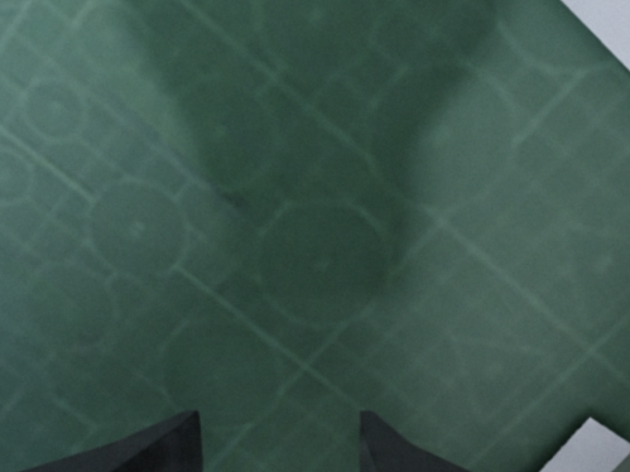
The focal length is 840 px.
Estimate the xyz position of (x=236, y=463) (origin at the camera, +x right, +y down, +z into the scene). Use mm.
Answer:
(-21, 60, 220)

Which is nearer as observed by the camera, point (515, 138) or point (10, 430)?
point (515, 138)

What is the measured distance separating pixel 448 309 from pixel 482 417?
0.031 metres

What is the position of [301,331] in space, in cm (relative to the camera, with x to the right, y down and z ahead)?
(-0.3, 2.3, 20.7)

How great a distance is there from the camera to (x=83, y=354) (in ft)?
0.700

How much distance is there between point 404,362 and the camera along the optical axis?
20.7 cm

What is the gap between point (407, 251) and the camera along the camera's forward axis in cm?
19.9

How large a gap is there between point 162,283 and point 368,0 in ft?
0.268

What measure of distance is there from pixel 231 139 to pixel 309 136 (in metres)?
0.018

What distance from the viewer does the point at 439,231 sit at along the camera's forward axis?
0.196m

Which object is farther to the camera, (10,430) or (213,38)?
(10,430)

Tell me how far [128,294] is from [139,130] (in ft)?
0.133

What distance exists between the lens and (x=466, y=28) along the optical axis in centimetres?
18.2

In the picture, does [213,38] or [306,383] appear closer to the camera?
[213,38]

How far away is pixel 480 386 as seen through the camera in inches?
8.19

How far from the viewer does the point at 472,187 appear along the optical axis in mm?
193

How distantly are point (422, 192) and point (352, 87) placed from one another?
29 millimetres

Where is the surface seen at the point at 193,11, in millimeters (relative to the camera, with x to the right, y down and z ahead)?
(-26, -48, 186)

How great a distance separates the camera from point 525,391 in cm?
20.7

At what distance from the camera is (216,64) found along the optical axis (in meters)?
0.189

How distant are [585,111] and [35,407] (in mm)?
154
